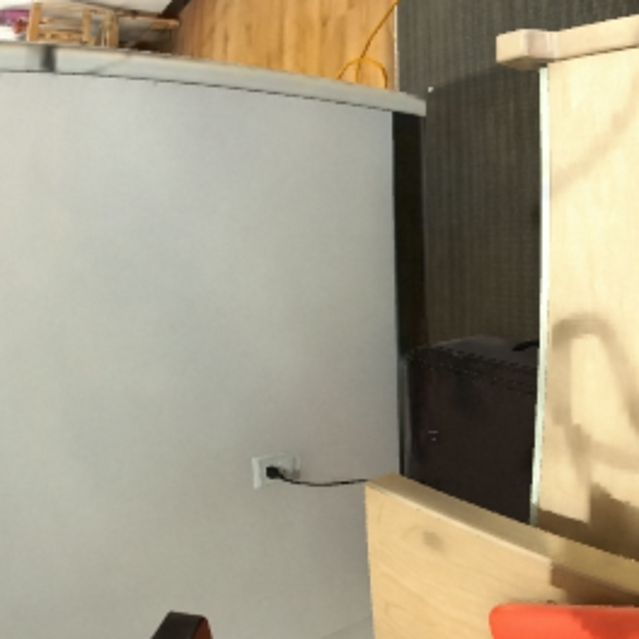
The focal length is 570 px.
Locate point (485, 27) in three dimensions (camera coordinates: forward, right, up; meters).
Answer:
(1.149, 0.360, 0.670)

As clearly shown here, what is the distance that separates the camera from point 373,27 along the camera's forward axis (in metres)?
1.484

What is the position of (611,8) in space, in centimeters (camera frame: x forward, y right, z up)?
(87.7, 53.9, 60.0)

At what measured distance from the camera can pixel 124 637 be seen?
3.392ft

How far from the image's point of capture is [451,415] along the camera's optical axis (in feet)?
3.509

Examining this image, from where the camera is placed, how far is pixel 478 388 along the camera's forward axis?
1004 millimetres

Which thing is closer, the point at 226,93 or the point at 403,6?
the point at 226,93

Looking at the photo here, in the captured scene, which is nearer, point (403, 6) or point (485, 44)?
point (485, 44)

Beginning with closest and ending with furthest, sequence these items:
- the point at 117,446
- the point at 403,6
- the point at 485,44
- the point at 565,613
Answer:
1. the point at 565,613
2. the point at 117,446
3. the point at 485,44
4. the point at 403,6

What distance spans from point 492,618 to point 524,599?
2.0cm

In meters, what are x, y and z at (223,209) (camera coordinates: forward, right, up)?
(1.097, -0.190, 0.211)

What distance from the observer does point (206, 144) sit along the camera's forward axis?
1.061 meters

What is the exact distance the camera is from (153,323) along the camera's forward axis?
104.3 cm

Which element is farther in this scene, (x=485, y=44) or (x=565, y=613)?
(x=485, y=44)

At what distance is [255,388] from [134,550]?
41.9 cm

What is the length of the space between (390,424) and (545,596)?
3.709ft

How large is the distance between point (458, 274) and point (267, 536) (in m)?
0.743

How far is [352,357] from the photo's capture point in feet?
4.257

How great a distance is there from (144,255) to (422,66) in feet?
2.757

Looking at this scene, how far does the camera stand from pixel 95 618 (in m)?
1.000

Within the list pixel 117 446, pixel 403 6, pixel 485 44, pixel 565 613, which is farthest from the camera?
pixel 403 6

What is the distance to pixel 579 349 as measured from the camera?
1.009ft
